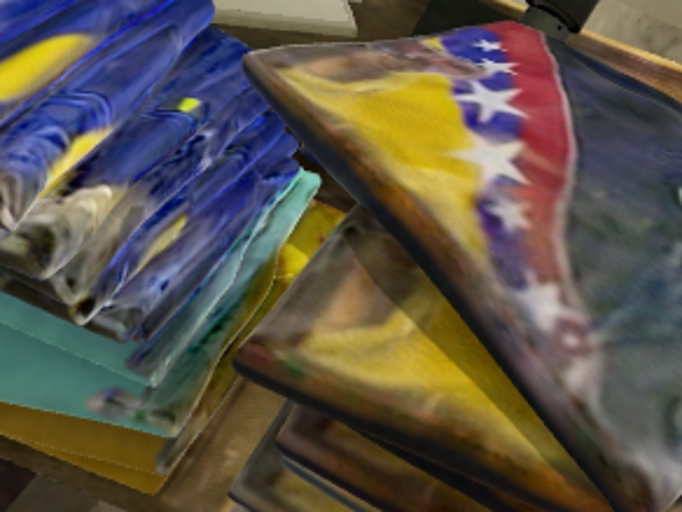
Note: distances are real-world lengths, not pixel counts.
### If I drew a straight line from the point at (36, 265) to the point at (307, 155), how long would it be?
roughly 30.4cm

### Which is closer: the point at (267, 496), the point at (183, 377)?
the point at (267, 496)

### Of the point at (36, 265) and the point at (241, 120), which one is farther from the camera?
the point at (241, 120)

